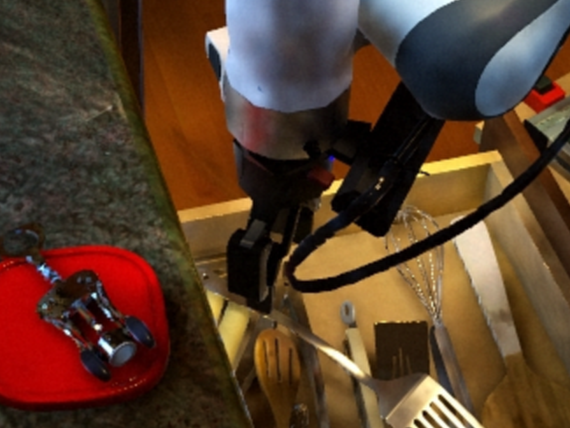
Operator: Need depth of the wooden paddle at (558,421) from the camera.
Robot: 1.45 m.
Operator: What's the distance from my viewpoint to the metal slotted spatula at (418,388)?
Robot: 1.42 m.
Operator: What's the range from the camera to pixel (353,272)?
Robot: 1.04 m.
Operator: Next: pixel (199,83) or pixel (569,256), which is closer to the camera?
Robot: Pixel (569,256).
